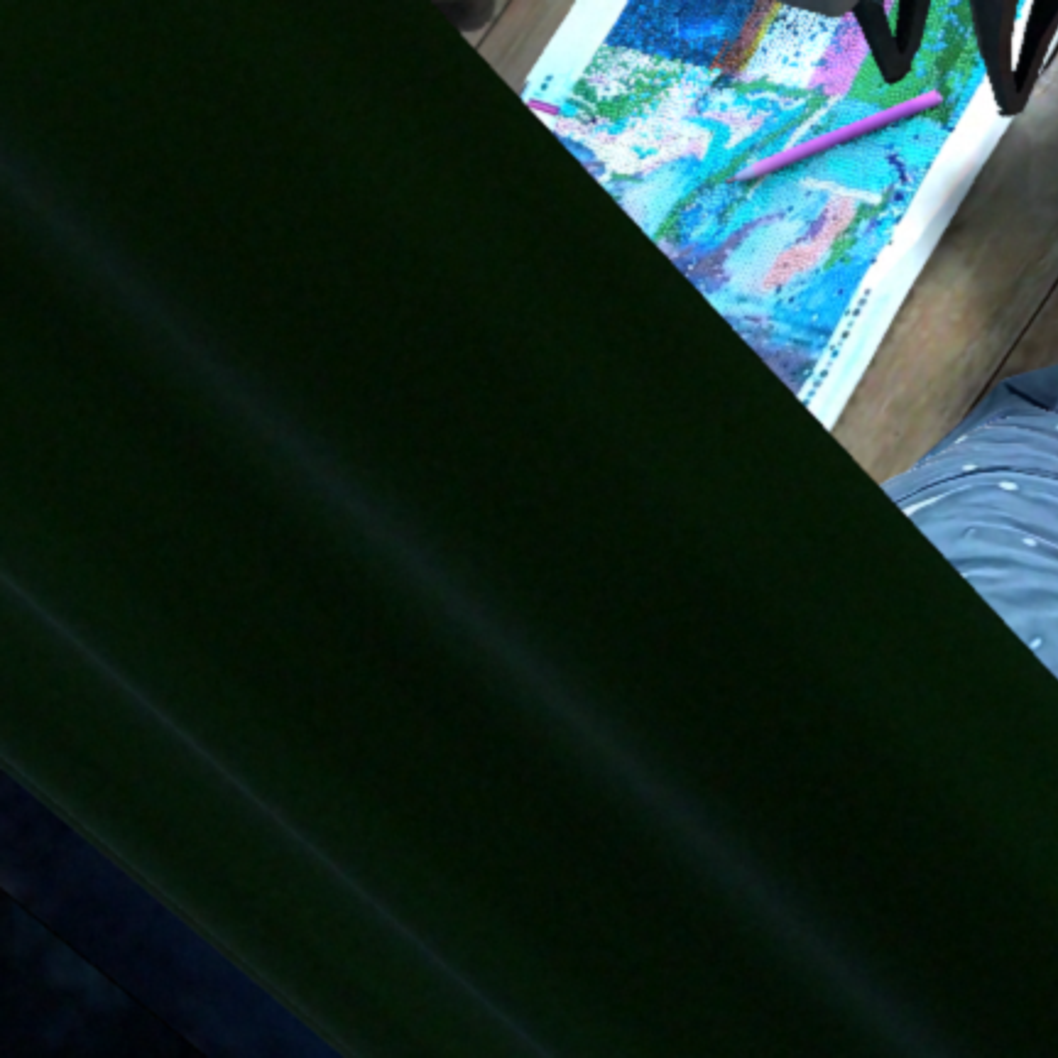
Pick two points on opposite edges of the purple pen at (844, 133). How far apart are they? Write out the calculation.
Physical size ≈ 11.8 cm
Edge pixels: (725, 182), (940, 95)
Size in the image = √((940 - 725)² + (182 - 95)²) = 232 px
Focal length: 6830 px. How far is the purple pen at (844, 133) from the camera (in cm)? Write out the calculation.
Distance = focal length · physical size / size in the image = 6830 · 11.8 / 232 = 347.4 cm
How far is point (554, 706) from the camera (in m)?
2.033
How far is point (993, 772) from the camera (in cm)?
203.2
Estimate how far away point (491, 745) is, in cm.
207.8
